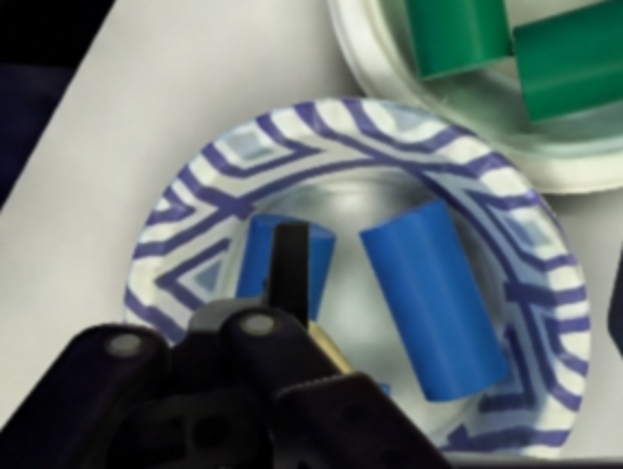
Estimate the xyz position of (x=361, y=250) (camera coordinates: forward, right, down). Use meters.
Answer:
(0.298, 0.017, 0.006)

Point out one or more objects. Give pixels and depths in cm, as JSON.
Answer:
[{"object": "blue cylinder", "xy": [424, 235], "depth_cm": 26.3}]

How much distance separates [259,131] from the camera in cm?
26.2

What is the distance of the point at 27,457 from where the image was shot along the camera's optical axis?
0.306ft

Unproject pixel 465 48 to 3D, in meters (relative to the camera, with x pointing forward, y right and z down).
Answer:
(0.252, 0.044, -0.053)

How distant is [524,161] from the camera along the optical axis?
10.44 inches

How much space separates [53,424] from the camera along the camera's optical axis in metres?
0.099

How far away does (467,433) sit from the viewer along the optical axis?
288 millimetres

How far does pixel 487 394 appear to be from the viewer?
0.289 meters

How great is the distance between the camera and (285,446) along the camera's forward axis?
101 millimetres

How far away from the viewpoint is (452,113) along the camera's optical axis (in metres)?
0.271
